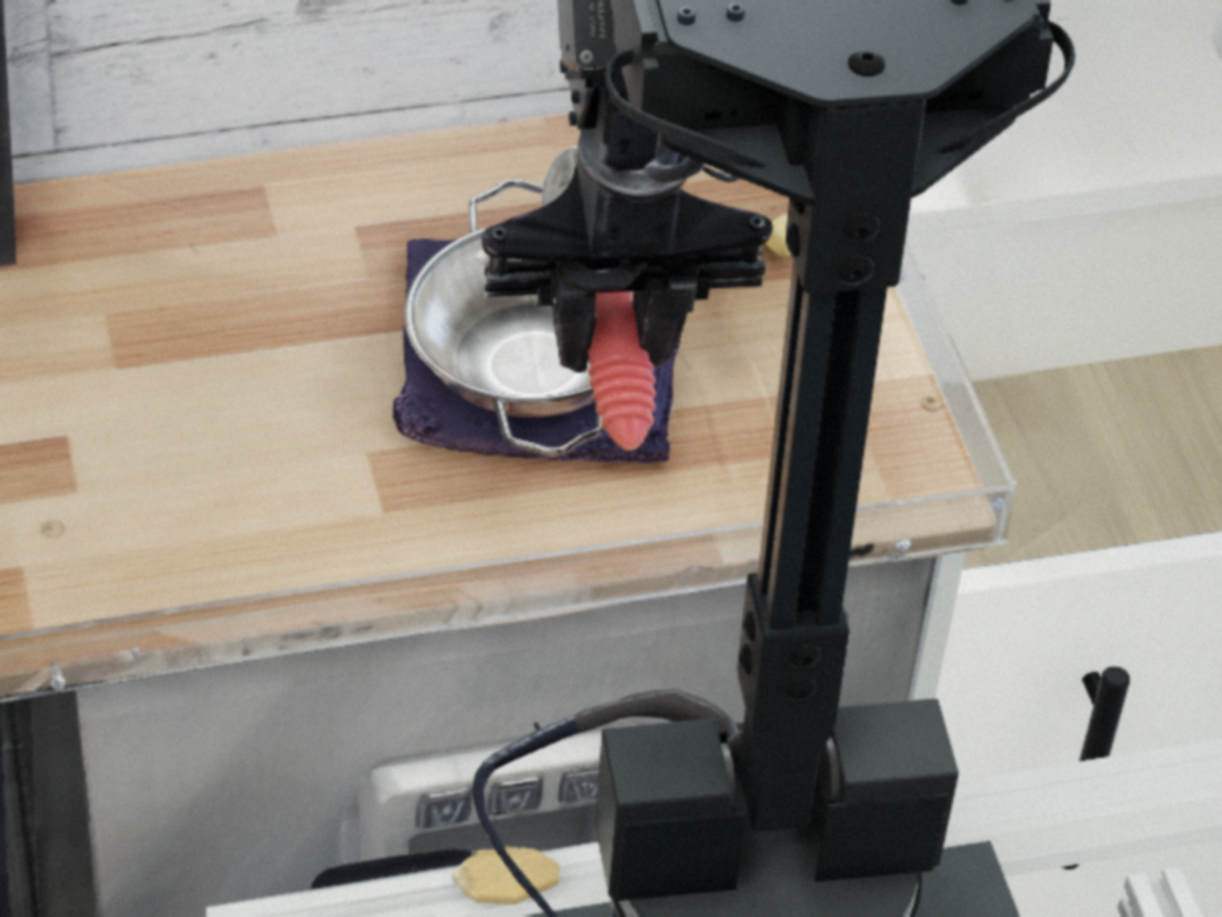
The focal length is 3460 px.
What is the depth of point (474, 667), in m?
1.31
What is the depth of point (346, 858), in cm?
138.0
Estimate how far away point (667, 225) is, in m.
1.19
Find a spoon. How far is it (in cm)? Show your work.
Location: (611, 344)
Edge pixels: (588, 375), (653, 366)
Apparent size = √((653 - 588)² + (375 - 366)²) = 66 px
True size ≈ 2.4 cm
Depth = focal length × true size / apparent size = 3460 × 2.4 / 66 = 125.8 cm
